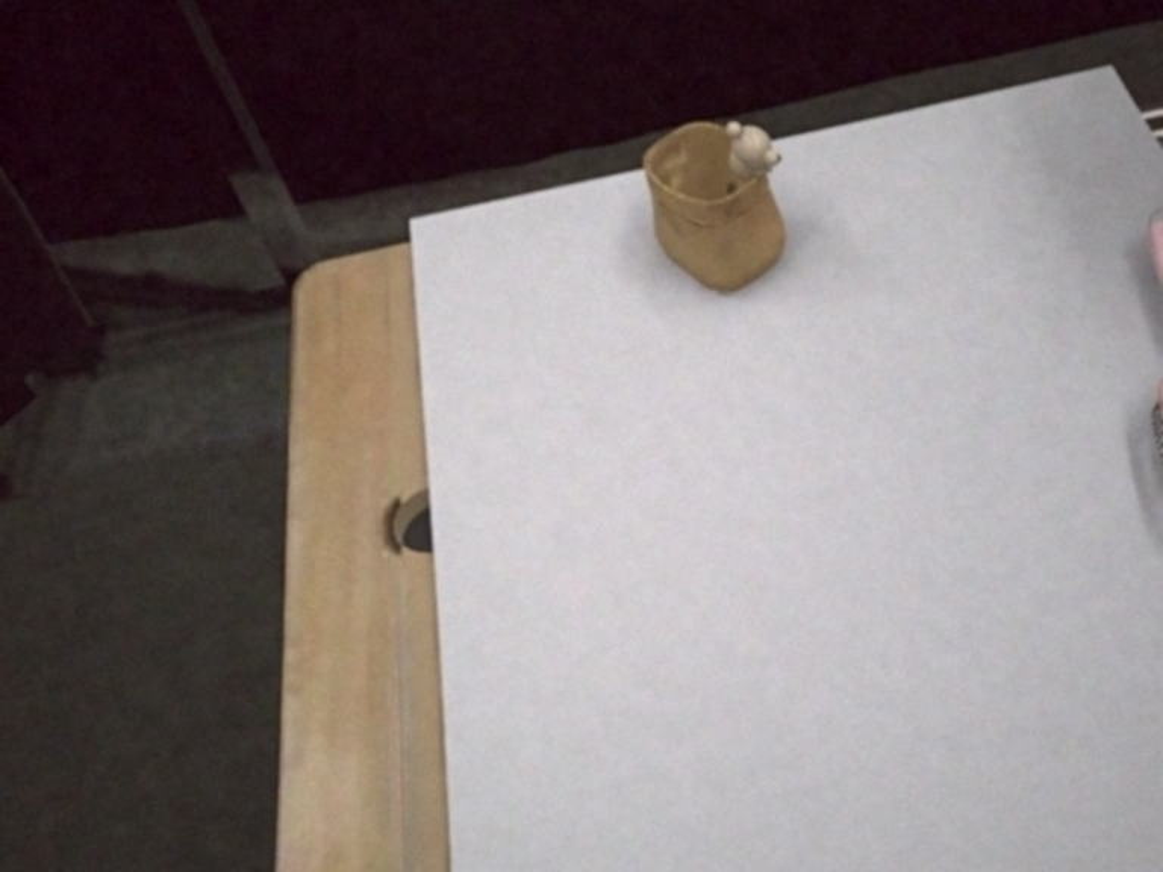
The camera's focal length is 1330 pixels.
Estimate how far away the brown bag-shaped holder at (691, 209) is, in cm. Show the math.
Actual size ≈ 10.5 cm
Edge pixels: (709, 124), (722, 290)
Size in pixels = sqrt((722 - 709)^2 + (290 - 124)^2) = 167 px
Distance from the camera = focal length * actual size / size in pixels = 1330 * 10.5 / 167 = 83.6 cm
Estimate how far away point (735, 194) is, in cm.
79.5
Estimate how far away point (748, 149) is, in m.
0.789
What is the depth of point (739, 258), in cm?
83.0
